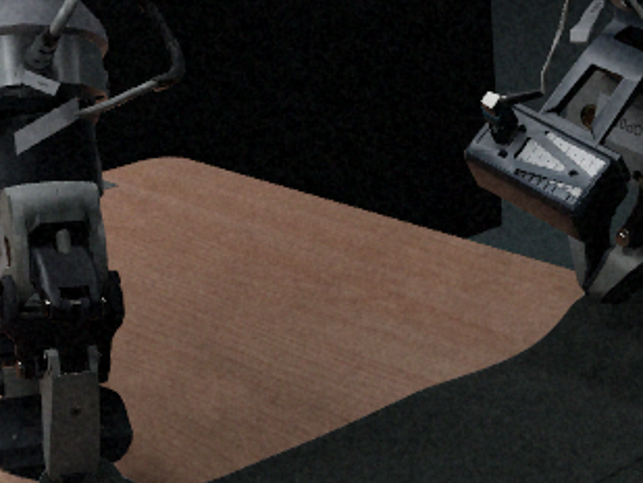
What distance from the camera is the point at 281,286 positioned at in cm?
102.5

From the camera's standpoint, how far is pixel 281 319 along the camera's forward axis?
977 mm

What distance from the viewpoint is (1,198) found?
2.480ft

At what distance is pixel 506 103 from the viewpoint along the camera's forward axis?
2.577ft

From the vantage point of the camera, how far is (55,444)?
0.747 meters

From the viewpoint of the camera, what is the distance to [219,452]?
2.720 ft

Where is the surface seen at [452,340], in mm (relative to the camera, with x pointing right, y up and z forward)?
(67, -50, 929)

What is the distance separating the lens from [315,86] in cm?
251.8

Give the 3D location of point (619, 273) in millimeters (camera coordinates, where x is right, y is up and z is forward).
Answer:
(143, -15, 874)

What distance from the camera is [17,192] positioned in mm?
746

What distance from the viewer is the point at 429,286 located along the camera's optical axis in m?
1.005
